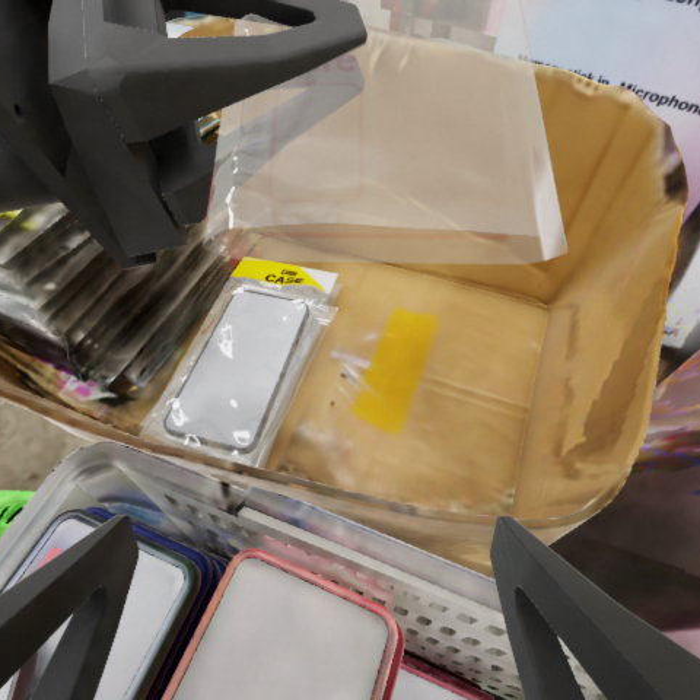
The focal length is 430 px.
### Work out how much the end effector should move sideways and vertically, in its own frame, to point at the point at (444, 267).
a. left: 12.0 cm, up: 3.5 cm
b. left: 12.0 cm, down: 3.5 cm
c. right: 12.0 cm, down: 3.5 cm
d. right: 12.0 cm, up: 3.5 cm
c

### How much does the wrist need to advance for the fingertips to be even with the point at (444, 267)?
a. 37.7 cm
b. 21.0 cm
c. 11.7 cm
a

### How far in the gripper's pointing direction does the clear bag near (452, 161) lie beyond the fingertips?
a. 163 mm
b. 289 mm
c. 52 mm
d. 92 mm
c

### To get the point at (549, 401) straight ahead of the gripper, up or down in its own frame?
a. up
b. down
b

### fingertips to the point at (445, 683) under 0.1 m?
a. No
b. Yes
a

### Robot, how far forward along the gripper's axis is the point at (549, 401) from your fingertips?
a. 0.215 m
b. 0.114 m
a

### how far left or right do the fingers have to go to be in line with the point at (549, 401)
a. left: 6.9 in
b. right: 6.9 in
b

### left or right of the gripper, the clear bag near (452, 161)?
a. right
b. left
a

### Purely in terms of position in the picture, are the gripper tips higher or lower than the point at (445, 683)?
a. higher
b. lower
a

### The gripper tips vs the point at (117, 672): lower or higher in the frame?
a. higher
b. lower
a

